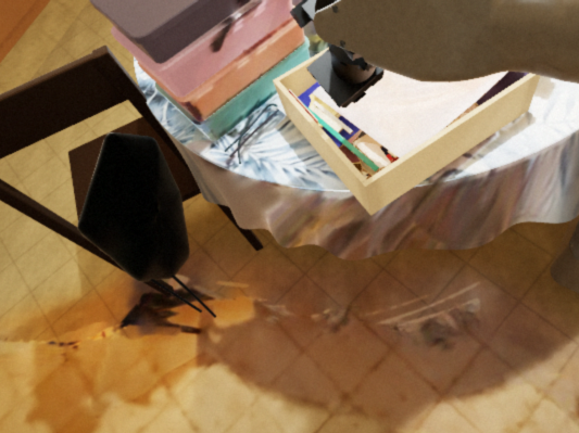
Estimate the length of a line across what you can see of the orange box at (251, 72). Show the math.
Actual span ~ 26.2 cm
Opposite edges: (190, 114), (305, 36)
Apparent span = sqrt((305 - 190)**2 + (114 - 36)**2) = 139 px
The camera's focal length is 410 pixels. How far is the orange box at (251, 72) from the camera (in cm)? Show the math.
Depth = focal length * actual span / apparent span = 410 * 26.2 / 139 = 77.3 cm
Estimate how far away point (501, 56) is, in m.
0.280
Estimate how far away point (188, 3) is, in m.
0.592
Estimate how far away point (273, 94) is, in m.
0.817
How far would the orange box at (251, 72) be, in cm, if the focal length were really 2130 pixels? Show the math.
Depth = focal length * actual span / apparent span = 2130 * 26.2 / 139 = 401.5 cm
